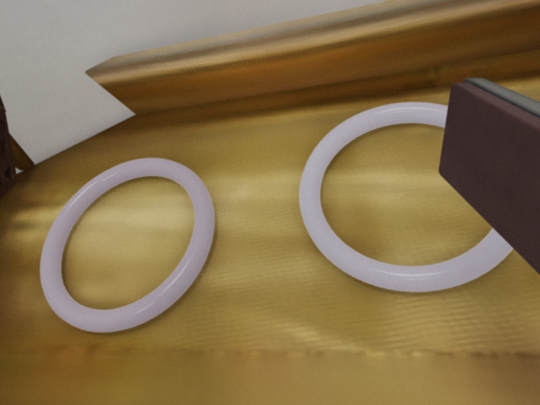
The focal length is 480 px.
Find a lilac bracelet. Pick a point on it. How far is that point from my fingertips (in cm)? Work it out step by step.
Where the fingertips would meet: at (230, 133), depth ≈ 9.6 cm
Lilac bracelet: at (55, 300), depth ≈ 17.2 cm
Forward = object depth - fingertip depth = 17.2 - 9.6 = 7.6 cm
Right of the fingertips ≈ -6.4 cm
Down from the fingertips ≈ 5.7 cm
Total distance = √(forward² + right² + down²) = √(7.6² + (-6.4)² + 5.7²) = 11.5 cm
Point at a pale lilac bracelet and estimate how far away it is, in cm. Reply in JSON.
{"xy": [374, 120], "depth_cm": 17.9}
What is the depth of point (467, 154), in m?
0.087
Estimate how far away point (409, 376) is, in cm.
13.1
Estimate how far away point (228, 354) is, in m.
0.150
